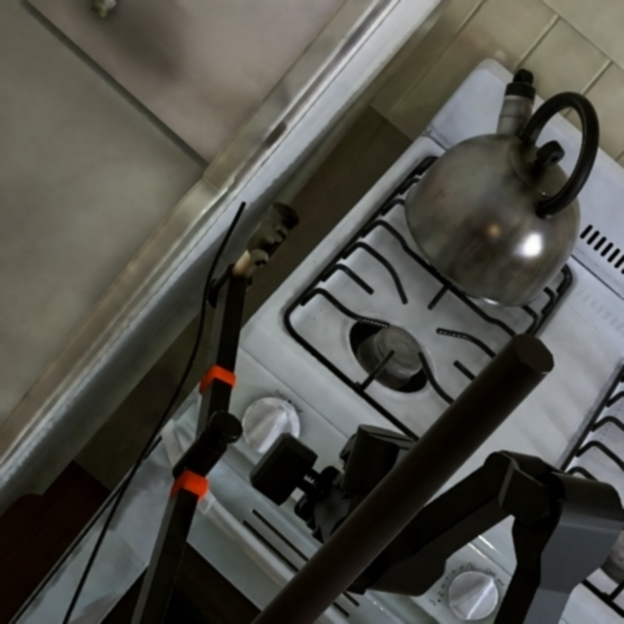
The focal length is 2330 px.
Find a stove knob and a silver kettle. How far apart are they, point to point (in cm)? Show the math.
Stove knob: pixel (475, 587), depth: about 239.7 cm
Silver kettle: pixel (459, 219), depth: about 255.6 cm
Gap across the image: about 38.4 cm
Depth gap = 255.6 - 239.7 = 15.9 cm
Distance = sqrt(gap across the image^2 + depth gap^2) = sqrt(38.4^2 + 15.9^2) = 41.6 cm
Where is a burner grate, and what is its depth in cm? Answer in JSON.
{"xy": [303, 295], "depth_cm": 247.9}
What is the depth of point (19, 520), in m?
3.342
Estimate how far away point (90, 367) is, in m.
2.328
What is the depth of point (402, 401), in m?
2.496
